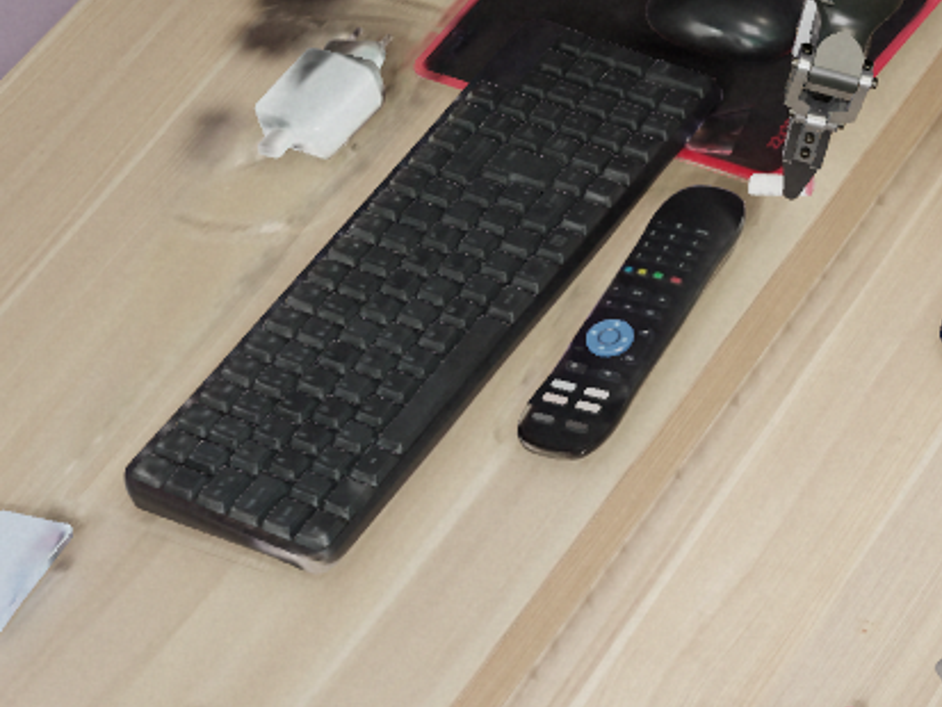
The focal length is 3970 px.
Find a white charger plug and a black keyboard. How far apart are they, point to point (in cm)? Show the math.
White charger plug: pixel (329, 101), depth ≈ 213.5 cm
Black keyboard: pixel (334, 361), depth ≈ 198.5 cm
Gap in the image plane ≈ 14.2 cm
Depth gap = 213.5 − 198.5 = 15.0 cm
Distance = √(gap in the image plane² + depth gap²) = √(14.2² + 15.0²) = 20.7 cm
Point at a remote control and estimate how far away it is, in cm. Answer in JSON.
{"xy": [580, 407], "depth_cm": 195.5}
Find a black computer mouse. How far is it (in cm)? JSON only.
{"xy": [721, 19], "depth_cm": 214.5}
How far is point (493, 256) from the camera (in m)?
2.033
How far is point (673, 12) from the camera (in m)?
2.161
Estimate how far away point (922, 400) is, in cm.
207.7
